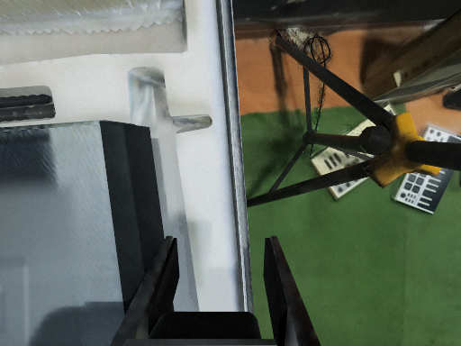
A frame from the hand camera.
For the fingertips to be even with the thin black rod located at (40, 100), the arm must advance five centimetres.
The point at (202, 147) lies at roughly eighteen centimetres from the camera.
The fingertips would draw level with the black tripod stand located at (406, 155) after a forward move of twenty-seven centimetres.
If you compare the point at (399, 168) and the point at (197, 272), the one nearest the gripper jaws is the point at (197, 272).
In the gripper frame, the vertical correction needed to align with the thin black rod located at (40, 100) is nine centimetres up.
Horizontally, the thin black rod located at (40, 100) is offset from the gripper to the left.
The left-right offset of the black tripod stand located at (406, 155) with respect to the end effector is twenty-nine centimetres to the right.
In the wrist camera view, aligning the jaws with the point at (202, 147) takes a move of one centimetre to the left and six centimetres up.
